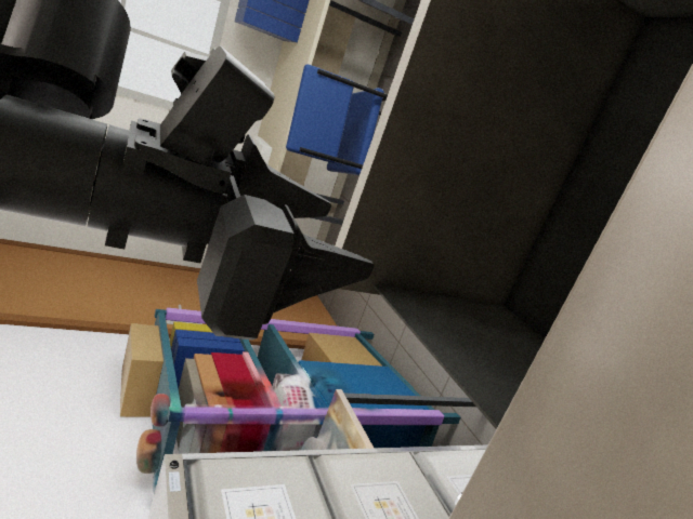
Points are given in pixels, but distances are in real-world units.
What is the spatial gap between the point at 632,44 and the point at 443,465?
1171 millimetres

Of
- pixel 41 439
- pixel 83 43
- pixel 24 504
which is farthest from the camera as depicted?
pixel 41 439

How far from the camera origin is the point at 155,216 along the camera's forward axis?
25.5cm

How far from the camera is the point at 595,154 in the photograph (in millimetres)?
618

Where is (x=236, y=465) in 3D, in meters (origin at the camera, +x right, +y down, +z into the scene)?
(-0.260, 0.488, 1.144)

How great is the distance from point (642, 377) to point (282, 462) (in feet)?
3.71

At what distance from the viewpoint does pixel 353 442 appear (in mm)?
1545

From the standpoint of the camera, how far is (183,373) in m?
2.03

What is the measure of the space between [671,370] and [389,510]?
3.685ft

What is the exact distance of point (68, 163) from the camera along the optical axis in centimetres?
23.2

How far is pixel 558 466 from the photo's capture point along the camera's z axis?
234 mm

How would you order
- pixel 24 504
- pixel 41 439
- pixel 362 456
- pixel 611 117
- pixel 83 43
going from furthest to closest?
1. pixel 41 439
2. pixel 24 504
3. pixel 362 456
4. pixel 611 117
5. pixel 83 43

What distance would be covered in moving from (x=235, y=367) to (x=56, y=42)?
1941 millimetres

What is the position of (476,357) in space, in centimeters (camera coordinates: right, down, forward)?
(13.8, 10.4, 51.2)

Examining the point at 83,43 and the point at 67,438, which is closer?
the point at 83,43

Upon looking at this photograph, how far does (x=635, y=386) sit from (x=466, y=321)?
392 mm

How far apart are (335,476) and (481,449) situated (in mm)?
550

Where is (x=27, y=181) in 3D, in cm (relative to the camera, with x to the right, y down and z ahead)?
(-15.0, -3.7, 22.7)

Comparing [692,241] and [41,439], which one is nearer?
[692,241]

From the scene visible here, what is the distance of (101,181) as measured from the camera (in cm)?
23.9

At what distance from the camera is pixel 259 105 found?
24.7cm

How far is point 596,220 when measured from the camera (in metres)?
0.60

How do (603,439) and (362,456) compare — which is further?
(362,456)
